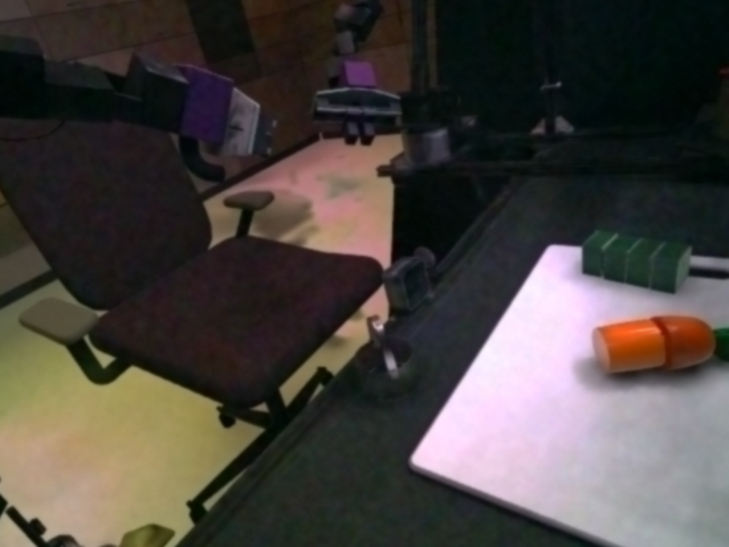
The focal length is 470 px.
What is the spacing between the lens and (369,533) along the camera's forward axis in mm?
320

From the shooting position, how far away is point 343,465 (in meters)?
0.373

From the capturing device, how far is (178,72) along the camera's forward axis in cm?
40.2

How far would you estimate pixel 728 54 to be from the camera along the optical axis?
2.651 ft

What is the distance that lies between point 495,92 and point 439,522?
3.108 ft

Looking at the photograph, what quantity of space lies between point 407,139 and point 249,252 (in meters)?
0.531

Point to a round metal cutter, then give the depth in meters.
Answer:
(395,378), 0.414 meters

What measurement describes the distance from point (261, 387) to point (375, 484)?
46.5 cm

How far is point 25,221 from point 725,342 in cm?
121.1

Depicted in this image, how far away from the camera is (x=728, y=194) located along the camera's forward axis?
0.637 metres

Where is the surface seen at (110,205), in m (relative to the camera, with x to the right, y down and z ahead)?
(-0.624, -0.164, 1.139)

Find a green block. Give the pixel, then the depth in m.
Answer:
(614, 256), 0.494 m

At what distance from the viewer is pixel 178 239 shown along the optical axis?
1282mm

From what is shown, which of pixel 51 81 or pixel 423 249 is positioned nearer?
pixel 51 81

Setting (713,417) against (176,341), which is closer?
(713,417)

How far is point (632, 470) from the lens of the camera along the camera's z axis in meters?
0.318

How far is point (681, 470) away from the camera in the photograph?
0.312 meters

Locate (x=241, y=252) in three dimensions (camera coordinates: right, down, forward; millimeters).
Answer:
(-329, -55, 1251)

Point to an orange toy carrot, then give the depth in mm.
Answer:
(685,343), 365 mm
